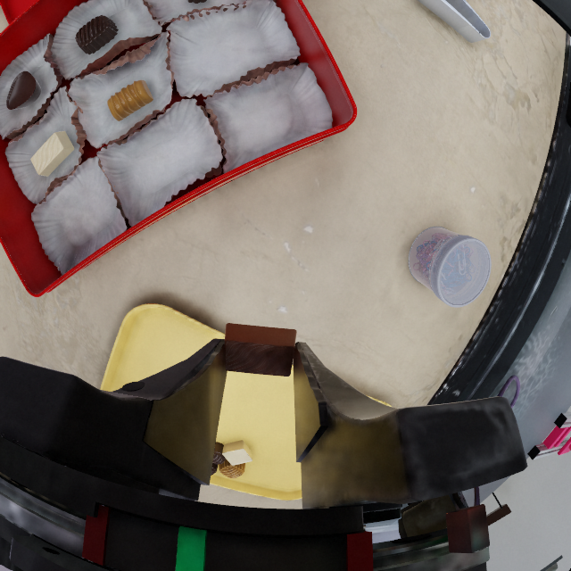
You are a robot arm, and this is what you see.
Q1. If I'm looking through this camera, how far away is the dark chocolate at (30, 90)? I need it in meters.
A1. Around 0.137 m

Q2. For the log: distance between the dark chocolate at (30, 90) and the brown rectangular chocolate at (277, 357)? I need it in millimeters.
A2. Around 276 mm

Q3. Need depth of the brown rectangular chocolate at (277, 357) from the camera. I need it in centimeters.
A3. Around 13.6 cm

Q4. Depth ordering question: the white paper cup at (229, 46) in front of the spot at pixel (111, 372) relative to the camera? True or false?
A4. True

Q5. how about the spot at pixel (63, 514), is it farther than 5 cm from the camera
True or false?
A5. False

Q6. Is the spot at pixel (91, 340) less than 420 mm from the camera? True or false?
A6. True

